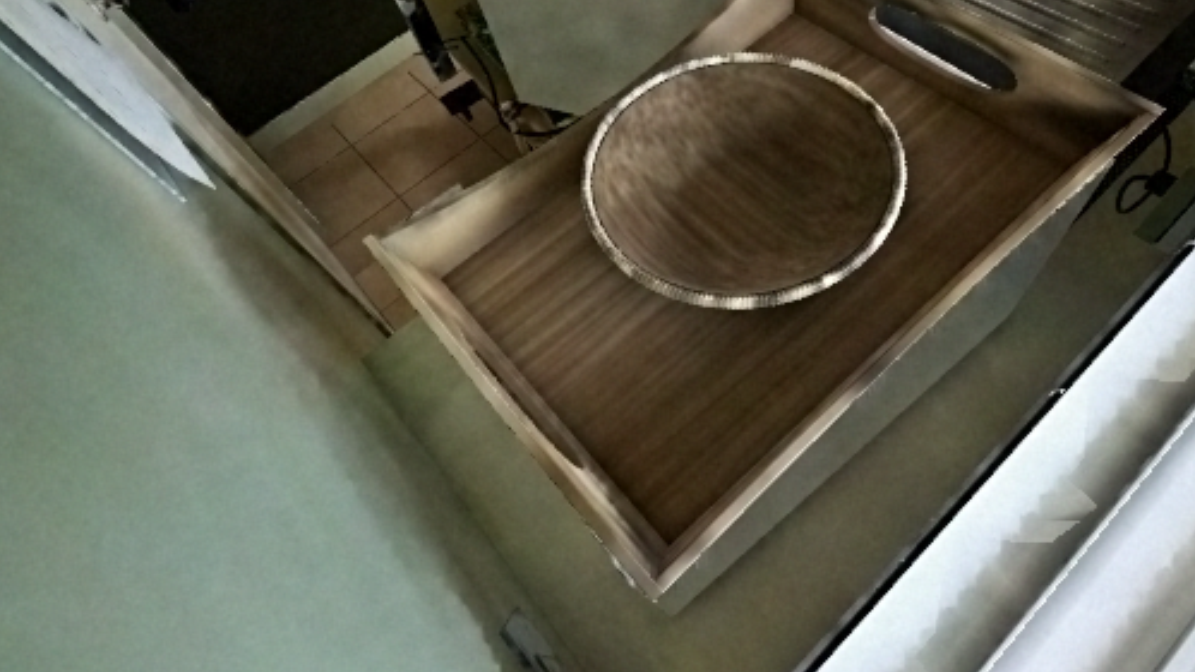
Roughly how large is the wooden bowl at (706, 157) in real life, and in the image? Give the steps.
Real span ≈ 24.7 cm
Edges: (581, 181), (904, 181)
Span in pixels = 904 − 581 = 323 px
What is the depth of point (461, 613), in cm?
47.3
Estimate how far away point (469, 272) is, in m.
0.590
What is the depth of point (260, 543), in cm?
29.1
